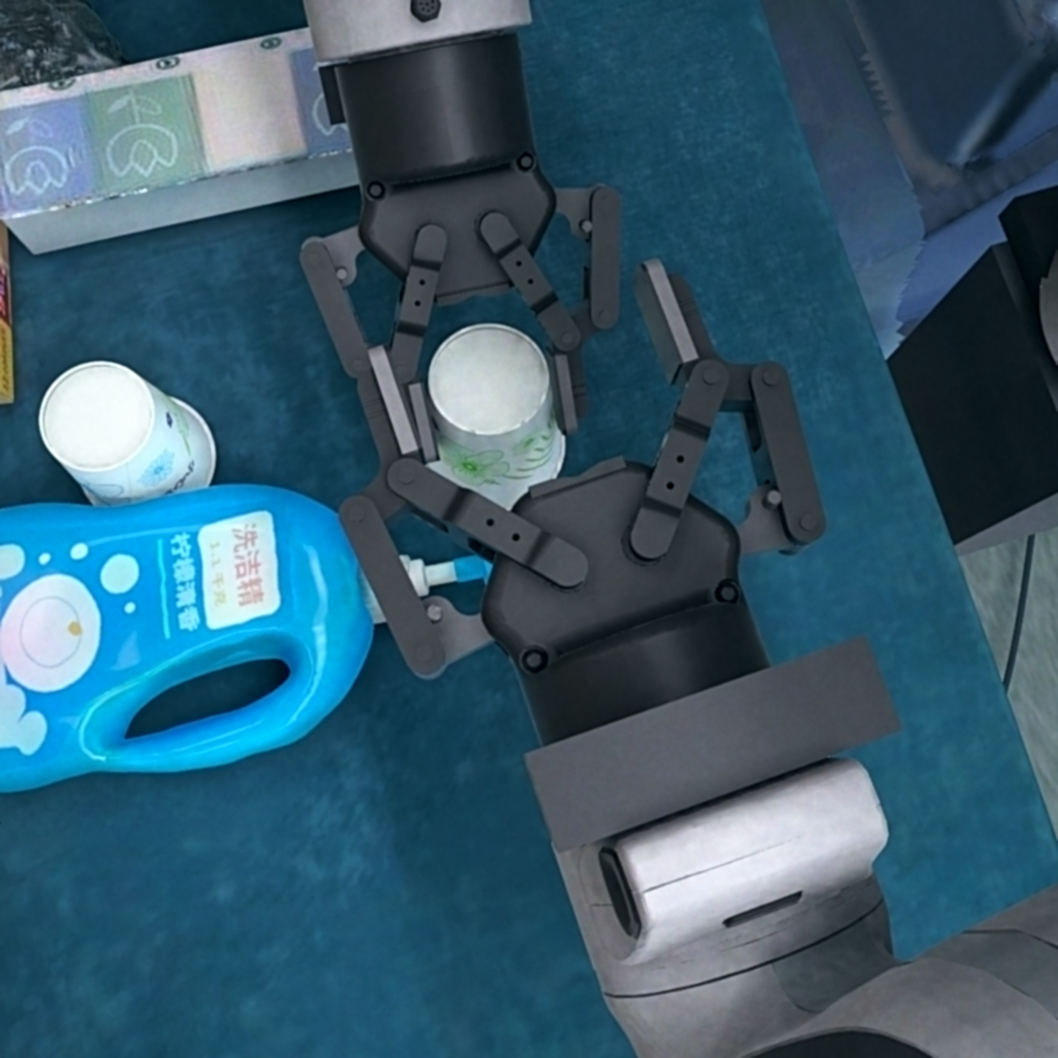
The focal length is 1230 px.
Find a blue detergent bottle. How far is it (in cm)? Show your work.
Location: (80, 567)
Opposite edges: (165, 495), (193, 768)
Apparent size = √((193 − 165)² + (768 − 495)²) = 274 px
True size ≈ 13.0 cm
Distance = focal length × true size / apparent size = 1230 × 13.0 / 274 = 58.4 cm
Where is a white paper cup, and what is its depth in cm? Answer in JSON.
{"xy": [137, 452], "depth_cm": 56.5}
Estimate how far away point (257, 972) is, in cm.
59.9
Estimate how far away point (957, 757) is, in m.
0.626
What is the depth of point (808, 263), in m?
0.677
